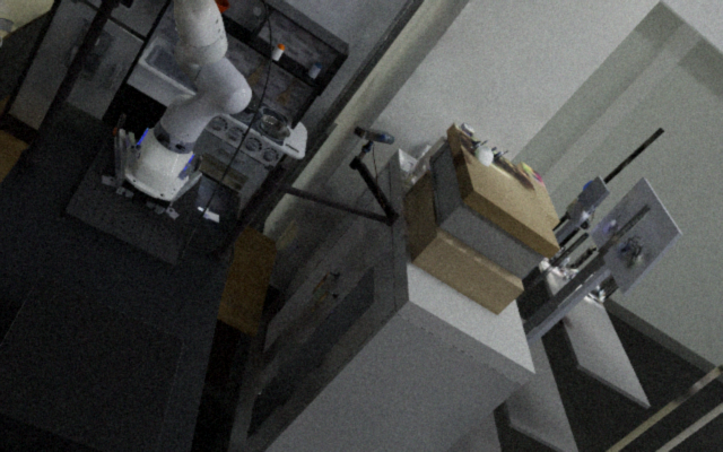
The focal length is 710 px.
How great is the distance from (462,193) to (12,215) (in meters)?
1.145

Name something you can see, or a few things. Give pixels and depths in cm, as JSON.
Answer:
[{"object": "silver frying pan", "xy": [281, 131], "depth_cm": 263.3}, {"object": "flat carton", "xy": [514, 194], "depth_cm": 213.9}]

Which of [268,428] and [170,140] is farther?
[268,428]

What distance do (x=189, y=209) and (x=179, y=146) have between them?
0.708 ft

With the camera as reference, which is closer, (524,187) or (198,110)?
(198,110)

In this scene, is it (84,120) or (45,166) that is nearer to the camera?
(45,166)

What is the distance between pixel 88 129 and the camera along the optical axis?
2.065 metres

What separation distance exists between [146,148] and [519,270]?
112.2 centimetres

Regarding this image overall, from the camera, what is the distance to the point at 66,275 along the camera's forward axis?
161.5 centimetres

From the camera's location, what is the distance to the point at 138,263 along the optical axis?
1.786 metres

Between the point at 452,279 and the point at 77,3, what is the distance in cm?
148.1

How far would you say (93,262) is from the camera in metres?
1.694

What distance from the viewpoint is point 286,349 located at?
2.552 m

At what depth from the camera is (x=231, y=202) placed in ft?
7.356

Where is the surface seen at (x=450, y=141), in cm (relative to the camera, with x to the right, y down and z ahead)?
(28.4, -27.0, 226.6)

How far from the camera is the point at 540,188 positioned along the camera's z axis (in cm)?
245.6

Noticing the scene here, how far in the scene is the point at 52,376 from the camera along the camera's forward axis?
1298 mm

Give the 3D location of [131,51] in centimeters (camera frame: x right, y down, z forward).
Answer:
(-76.4, -58.0, 234.8)
